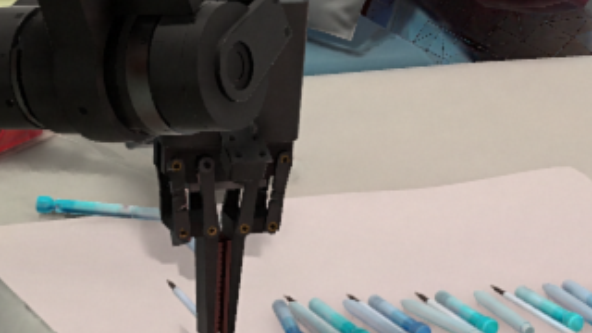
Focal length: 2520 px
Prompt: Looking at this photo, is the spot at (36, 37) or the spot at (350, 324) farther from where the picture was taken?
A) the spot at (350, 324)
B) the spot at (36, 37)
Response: A

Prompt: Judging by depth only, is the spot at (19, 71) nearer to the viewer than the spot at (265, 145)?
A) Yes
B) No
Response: A

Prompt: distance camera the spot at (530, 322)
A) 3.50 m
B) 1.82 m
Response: B

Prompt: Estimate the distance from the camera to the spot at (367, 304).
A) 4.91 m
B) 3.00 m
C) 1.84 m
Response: C

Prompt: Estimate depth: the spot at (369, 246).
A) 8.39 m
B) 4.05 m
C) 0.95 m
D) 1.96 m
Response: D

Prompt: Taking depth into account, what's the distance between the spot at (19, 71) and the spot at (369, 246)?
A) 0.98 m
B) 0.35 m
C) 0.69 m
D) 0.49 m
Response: C

